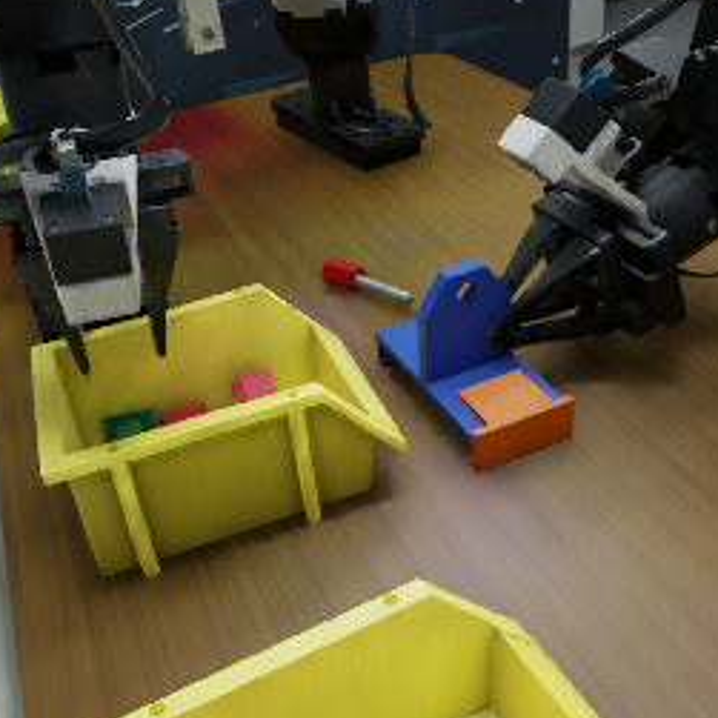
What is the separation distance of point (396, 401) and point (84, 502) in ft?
0.659

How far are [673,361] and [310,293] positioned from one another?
0.257m

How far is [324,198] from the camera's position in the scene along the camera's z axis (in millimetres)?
793

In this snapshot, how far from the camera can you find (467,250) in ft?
2.259

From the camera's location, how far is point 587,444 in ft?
1.621

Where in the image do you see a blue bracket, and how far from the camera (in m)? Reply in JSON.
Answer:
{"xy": [479, 381], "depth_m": 0.512}

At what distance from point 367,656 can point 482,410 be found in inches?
7.56

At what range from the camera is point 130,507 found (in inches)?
16.38

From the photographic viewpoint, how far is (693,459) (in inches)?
18.81

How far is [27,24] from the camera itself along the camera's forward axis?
0.342 meters

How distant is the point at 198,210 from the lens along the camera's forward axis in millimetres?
799

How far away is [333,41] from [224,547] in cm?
52.6

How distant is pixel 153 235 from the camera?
0.410 m

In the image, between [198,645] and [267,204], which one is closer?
[198,645]

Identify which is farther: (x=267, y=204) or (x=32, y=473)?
(x=267, y=204)

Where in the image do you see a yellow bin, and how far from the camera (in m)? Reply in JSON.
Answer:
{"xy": [244, 456], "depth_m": 0.436}

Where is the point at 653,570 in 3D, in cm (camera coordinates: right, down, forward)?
(13.5, 9.7, 42.0)

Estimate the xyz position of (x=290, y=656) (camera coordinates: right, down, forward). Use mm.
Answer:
(-24, 100, 302)
